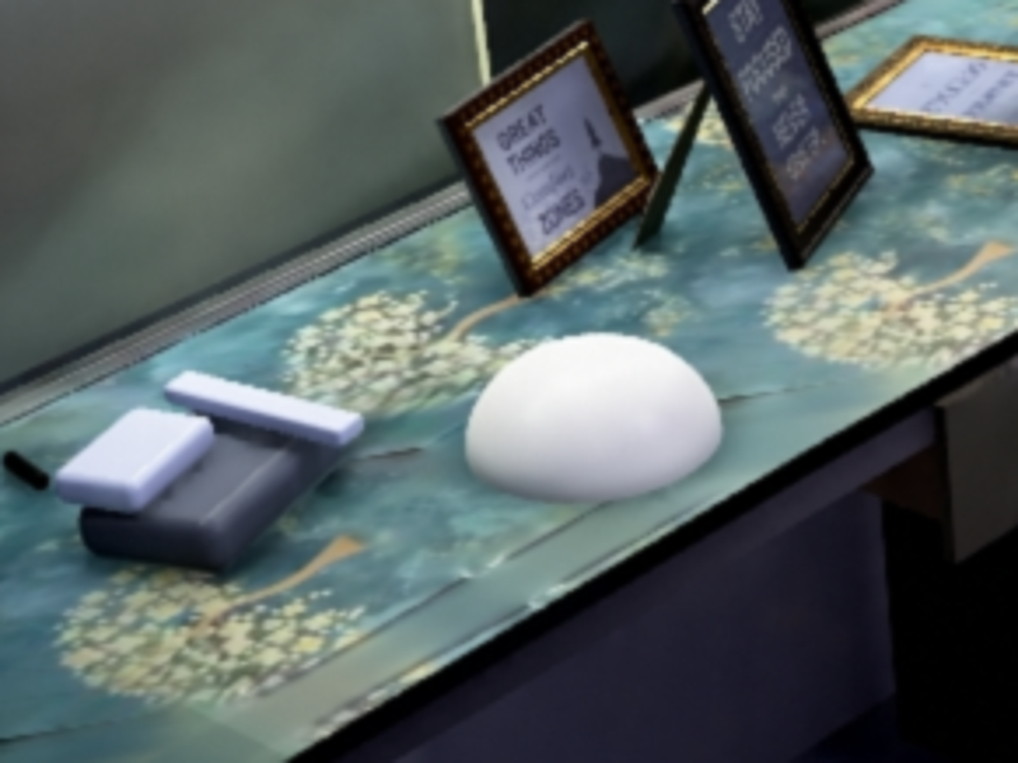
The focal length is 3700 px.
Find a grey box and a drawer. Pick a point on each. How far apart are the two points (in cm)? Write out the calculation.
Grey box: pixel (148, 488), depth: about 259.9 cm
Drawer: pixel (974, 460), depth: about 286.4 cm
Gap in the image plane: about 57.9 cm
Depth gap = 286.4 - 259.9 = 26.5 cm
Straight-line distance = sqrt(gap in the image plane^2 + depth gap^2) = sqrt(57.9^2 + 26.5^2) = 63.7 cm
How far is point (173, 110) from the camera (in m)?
2.912
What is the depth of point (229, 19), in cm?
293.0
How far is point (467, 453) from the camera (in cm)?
272.7
